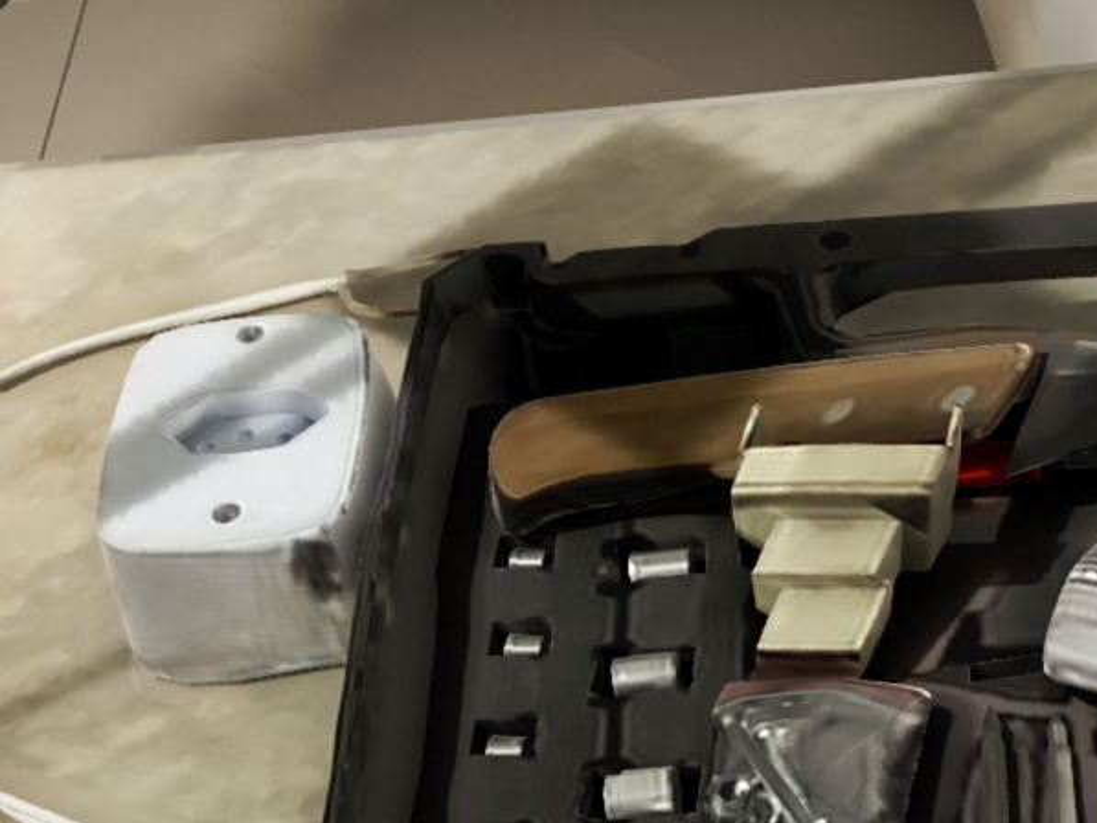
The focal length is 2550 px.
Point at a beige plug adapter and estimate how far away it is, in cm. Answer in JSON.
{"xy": [859, 515], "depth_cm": 58.4}
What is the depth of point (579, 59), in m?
2.367
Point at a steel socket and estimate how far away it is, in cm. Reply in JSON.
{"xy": [634, 678], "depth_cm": 59.4}
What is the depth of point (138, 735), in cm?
61.8
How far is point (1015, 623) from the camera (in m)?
0.598
